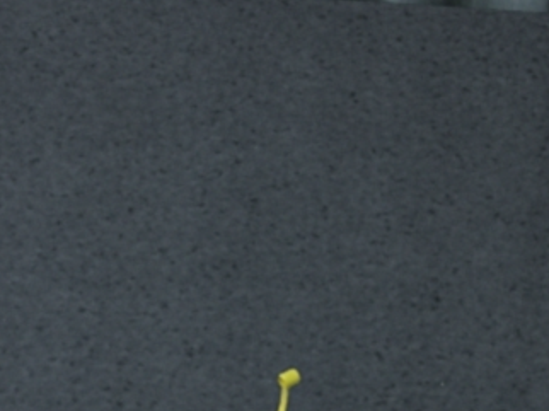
Query: What's the camera's distance to pixel (203,142)? (Unit: centimeters)
Result: 356
Query: Checking: how far is pixel (444,159) from my camera right now? (Unit: centimeters)
Result: 355
Query: How much distance lies between pixel (98,58) and pixel (7,270), point to point? (Unit: centimeters)
Result: 26
Query: What is the depth value of pixel (7,270)? (Unit: centimeters)
Result: 345
Query: How far off is pixel (382,294) from whoever took this picture? (Unit: centimeters)
Result: 344
Query: the depth at pixel (98,58)? (Unit: centimeters)
Result: 363
